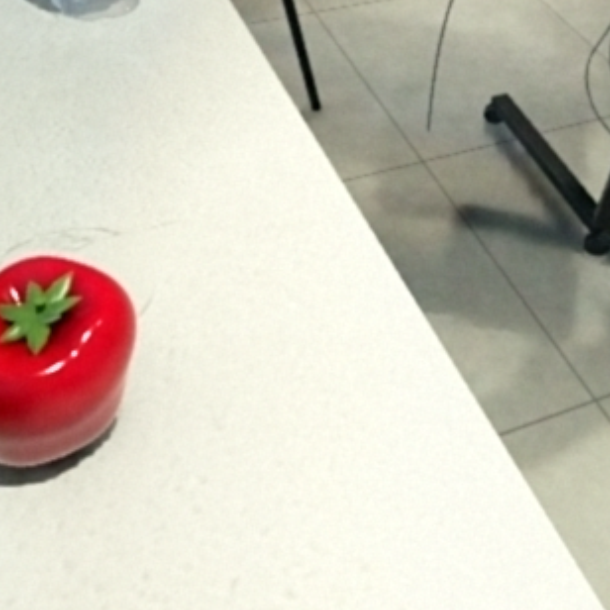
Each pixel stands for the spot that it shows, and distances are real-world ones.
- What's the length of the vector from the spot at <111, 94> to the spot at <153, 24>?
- 7.9 cm
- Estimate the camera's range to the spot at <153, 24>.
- 54.6 cm
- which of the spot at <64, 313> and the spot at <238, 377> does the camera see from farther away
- The spot at <238, 377>
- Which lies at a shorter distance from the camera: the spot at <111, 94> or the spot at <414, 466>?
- The spot at <414, 466>
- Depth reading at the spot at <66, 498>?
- 34.2 cm
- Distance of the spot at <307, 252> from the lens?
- 42.6 cm
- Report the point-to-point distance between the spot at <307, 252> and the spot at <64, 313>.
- 13.9 cm
